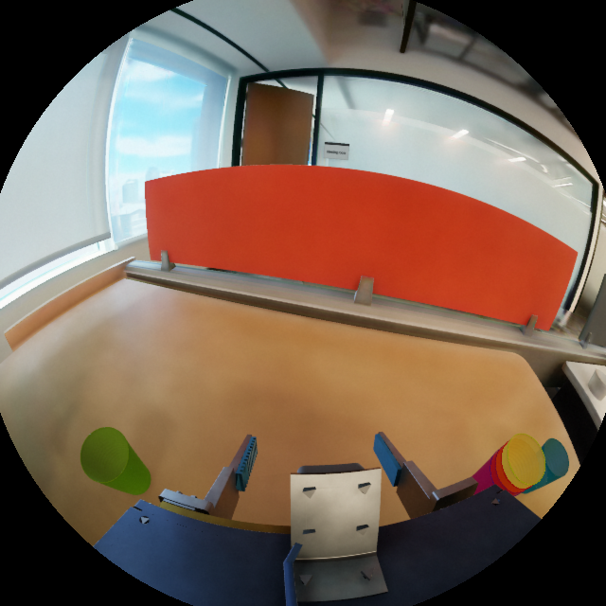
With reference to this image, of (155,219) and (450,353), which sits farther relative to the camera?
(155,219)

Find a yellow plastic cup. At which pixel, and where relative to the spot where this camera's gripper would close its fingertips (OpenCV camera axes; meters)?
(515, 437), offset (0.253, 0.057, 0.000)

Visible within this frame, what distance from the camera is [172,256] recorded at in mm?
656

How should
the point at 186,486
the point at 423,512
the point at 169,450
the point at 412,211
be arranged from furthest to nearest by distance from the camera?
the point at 412,211, the point at 169,450, the point at 186,486, the point at 423,512

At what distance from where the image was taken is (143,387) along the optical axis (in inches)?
12.30

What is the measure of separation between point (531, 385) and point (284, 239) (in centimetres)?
78.2

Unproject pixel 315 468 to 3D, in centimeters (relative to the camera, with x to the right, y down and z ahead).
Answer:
(0.4, 5.7, 6.2)

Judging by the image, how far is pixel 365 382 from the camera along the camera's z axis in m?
0.387

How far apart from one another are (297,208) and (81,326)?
70.9 centimetres

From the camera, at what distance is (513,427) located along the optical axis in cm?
24.7

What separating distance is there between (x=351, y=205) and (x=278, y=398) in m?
0.430

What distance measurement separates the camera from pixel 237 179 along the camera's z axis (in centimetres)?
49.8

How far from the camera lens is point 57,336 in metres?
0.354

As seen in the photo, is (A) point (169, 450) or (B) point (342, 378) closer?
(A) point (169, 450)

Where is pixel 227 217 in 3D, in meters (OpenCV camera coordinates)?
(-0.206, -0.234, 0.552)

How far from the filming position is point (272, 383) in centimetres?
37.1

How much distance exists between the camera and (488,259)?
0.426 metres

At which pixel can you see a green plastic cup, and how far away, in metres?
(111,459), 0.159 metres

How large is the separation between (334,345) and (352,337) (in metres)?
0.056
